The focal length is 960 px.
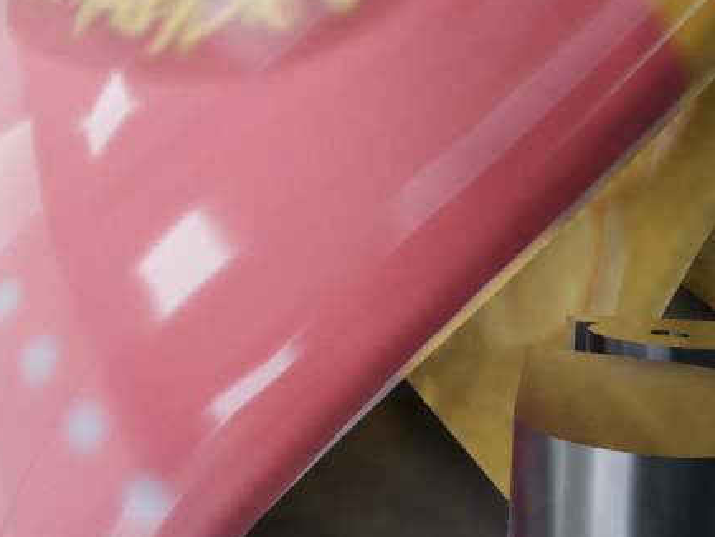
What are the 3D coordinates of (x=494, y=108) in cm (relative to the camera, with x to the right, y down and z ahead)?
(1.1, -1.3, 7.8)

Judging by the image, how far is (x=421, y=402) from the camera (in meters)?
0.189

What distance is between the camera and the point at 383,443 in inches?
6.93

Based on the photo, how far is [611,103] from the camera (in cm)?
7.7

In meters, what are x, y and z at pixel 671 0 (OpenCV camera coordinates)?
(0.025, -0.021, 0.076)

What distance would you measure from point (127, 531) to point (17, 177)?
38mm

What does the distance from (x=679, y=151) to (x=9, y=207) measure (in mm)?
101

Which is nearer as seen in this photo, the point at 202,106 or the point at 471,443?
the point at 202,106

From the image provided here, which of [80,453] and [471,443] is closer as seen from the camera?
[80,453]

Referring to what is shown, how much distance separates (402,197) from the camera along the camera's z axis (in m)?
0.079

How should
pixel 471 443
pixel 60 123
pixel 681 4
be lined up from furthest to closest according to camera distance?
pixel 471 443 → pixel 60 123 → pixel 681 4

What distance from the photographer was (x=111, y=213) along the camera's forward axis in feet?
0.287

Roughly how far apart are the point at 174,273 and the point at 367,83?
2.3 cm

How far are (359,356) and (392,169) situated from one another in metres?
0.016

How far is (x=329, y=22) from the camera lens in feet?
0.285

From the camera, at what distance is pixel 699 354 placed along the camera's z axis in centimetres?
7.0

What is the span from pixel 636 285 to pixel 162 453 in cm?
9.5

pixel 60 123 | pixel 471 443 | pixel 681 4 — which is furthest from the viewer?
pixel 471 443

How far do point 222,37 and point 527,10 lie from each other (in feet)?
0.100

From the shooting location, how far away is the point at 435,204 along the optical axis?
78 mm

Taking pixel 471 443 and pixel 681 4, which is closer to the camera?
pixel 681 4

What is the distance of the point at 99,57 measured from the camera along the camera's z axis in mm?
100

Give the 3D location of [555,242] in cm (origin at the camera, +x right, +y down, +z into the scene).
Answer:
(3.2, -0.4, 15.7)
